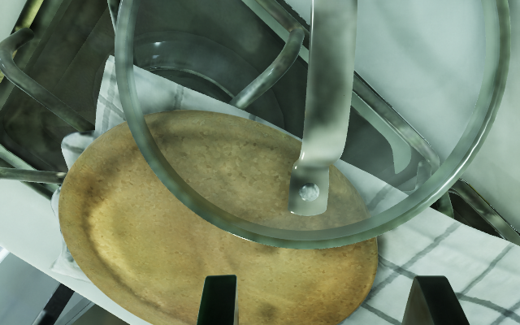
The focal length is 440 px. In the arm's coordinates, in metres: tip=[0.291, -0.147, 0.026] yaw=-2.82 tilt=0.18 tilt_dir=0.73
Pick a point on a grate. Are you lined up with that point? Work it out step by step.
Grate: pixel (20, 27)
Where the gripper would land: (329, 151)
Error right in the image: about -0.168 m
Error up in the image: about 0.009 m
Image right, in the arm's axes = (cos(yaw), sin(yaw)) = (cos(-2.82), sin(-2.82)) = (-0.949, -0.316)
Image up, in the arm's axes = (-sin(yaw), cos(yaw)) = (0.316, -0.949)
Move = error right * image right + error up * image up = -0.168 * (-0.949, -0.316) + 0.009 * (0.316, -0.949) = (0.162, 0.045) m
Goal = tip + move = (0.291, -0.147) + (0.162, 0.045) = (0.453, -0.102) m
Distance to move = sqrt(0.162^2 + 0.045^2) = 0.168 m
Lined up (within 0.02 m)? 0.168 >= 0.02, so no
